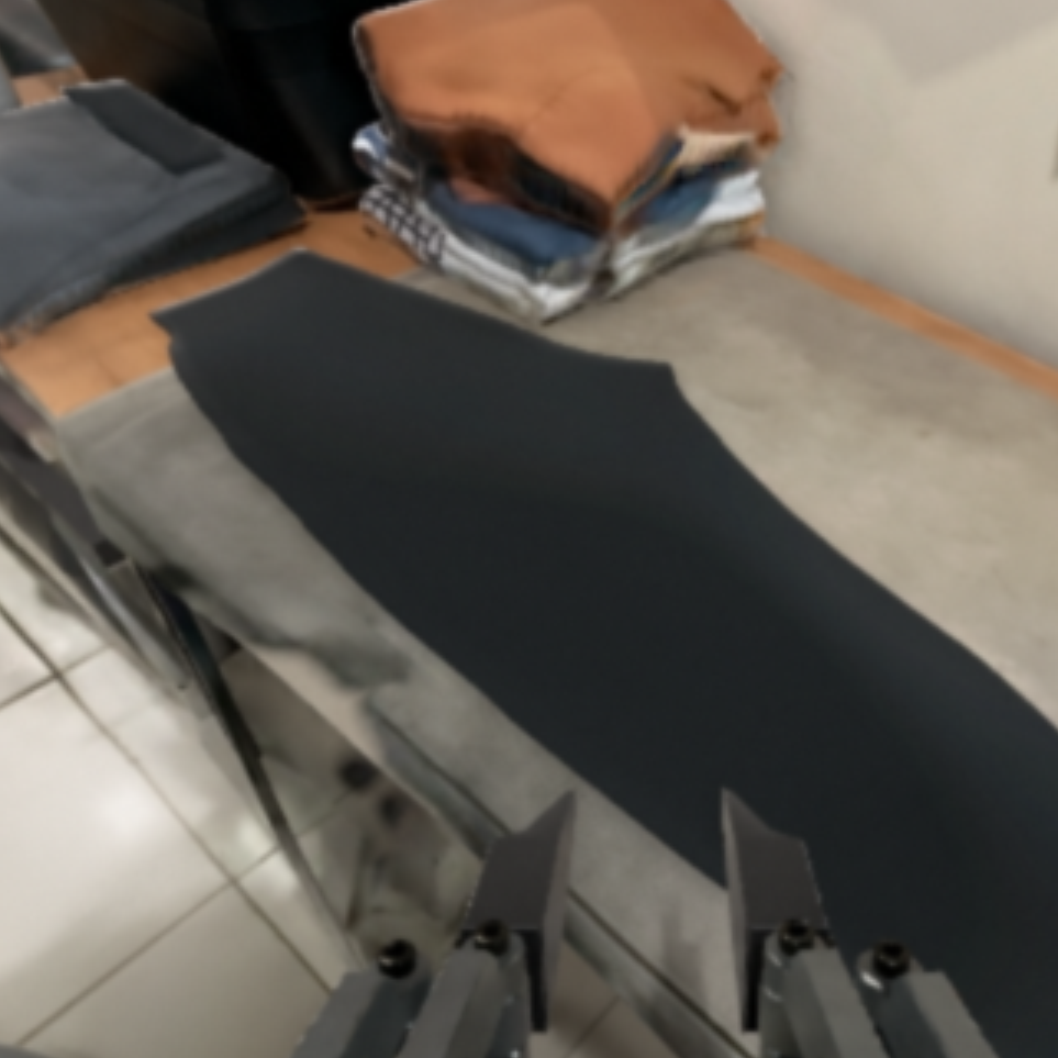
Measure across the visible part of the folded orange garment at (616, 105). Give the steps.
Actual span ≈ 24.5 cm
Edge pixels: (376, 105), (773, 105)
Apparent span = 773 - 376 = 397 px
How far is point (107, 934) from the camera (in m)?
1.122
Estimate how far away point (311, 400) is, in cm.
43.5
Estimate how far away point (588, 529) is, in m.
0.392
